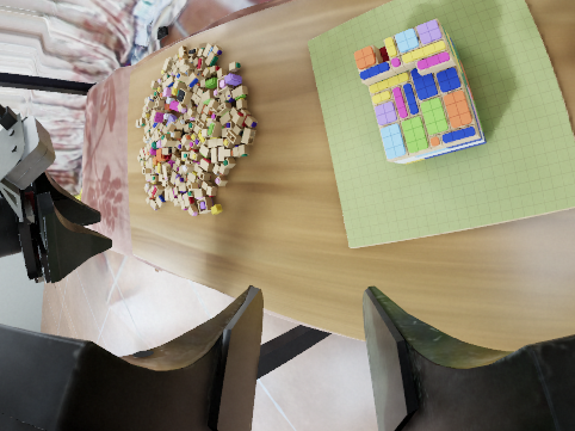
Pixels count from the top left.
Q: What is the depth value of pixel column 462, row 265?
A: 9.4 inches
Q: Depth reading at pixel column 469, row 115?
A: 7.4 inches
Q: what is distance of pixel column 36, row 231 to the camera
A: 10.8 inches
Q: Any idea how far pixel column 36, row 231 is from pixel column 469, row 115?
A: 14.2 inches
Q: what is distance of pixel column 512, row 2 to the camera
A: 7.4 inches
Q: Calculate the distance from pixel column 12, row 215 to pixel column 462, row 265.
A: 14.6 inches
